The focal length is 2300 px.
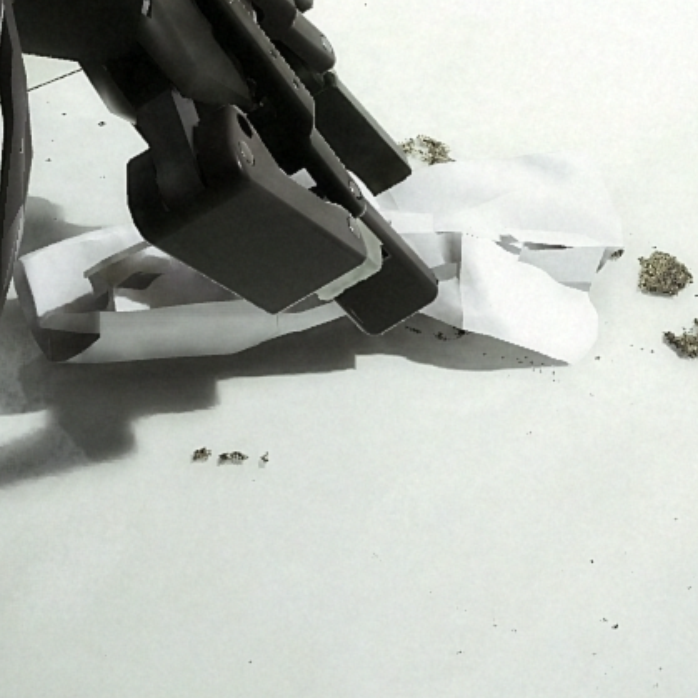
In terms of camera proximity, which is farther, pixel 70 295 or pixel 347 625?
pixel 70 295

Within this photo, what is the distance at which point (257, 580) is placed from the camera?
510 millimetres

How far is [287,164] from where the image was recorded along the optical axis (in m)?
0.53

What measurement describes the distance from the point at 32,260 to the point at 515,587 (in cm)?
14.6

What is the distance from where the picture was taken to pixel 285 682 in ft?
1.59

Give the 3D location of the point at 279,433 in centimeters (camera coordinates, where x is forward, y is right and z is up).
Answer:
(55.1, -1.7, -2.0)

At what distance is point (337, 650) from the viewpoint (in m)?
0.49

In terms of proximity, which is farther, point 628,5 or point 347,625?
point 628,5

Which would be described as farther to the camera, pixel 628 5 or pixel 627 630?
pixel 628 5

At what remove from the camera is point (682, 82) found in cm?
69.2

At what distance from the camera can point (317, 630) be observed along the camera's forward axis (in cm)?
49.8

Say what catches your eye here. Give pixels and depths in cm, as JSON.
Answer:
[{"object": "spilled debris", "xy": [667, 267], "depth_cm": 60.8}]

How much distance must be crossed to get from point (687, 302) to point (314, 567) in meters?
0.14

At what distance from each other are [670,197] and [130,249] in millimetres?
168

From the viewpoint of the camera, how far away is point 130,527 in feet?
1.71

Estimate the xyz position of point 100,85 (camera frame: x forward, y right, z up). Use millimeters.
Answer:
(483, -52, 55)

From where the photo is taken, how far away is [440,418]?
1.830ft

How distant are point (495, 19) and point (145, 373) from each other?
211 mm
